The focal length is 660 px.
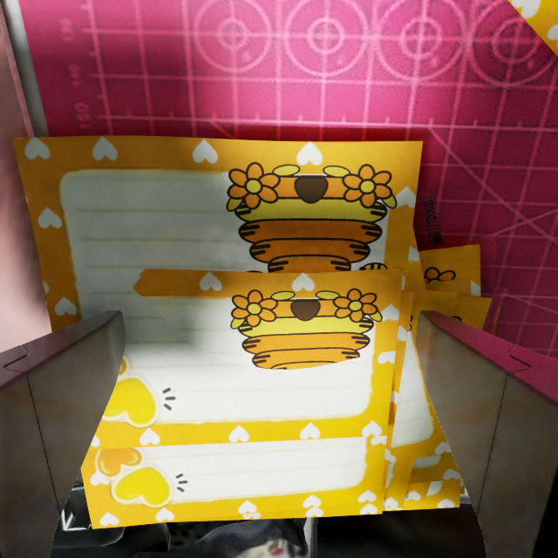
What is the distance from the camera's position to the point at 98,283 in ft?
0.577

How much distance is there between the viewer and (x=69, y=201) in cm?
16.4

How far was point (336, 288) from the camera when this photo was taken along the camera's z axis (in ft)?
0.571

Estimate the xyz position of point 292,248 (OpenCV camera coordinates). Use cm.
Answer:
(0.3, -0.8, 16.8)

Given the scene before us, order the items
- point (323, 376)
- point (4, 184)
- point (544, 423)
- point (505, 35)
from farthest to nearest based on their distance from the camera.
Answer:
1. point (323, 376)
2. point (4, 184)
3. point (505, 35)
4. point (544, 423)

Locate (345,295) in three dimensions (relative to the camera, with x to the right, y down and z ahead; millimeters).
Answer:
(18, 4, 176)

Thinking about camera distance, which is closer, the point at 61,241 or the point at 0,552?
the point at 0,552

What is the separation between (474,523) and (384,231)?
138mm

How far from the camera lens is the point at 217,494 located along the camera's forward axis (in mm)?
216

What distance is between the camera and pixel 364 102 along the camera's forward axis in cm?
15.1

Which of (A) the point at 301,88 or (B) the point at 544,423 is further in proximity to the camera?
(A) the point at 301,88

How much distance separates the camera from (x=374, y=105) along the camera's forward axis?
0.152 metres

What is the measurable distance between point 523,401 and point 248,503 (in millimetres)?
130

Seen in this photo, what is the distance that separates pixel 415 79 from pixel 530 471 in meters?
0.086

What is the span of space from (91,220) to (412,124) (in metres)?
0.083

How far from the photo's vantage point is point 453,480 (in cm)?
22.9

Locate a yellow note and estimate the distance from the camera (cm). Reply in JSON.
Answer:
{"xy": [173, 397], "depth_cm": 19.3}

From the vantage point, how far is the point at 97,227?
0.551 ft
